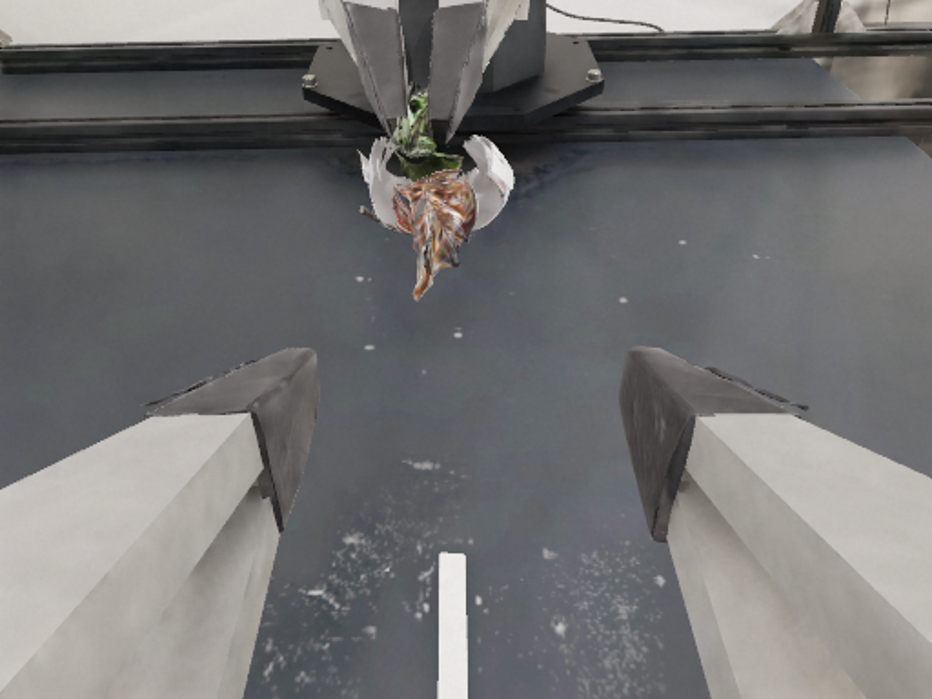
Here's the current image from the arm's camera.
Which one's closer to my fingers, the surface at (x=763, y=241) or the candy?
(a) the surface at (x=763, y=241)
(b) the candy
b
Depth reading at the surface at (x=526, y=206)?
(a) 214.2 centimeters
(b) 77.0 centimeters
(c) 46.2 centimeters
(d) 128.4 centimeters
c
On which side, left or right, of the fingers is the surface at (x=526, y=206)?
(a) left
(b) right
b
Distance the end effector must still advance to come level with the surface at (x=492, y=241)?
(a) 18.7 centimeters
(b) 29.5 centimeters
b
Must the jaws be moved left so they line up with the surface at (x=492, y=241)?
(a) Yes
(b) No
b
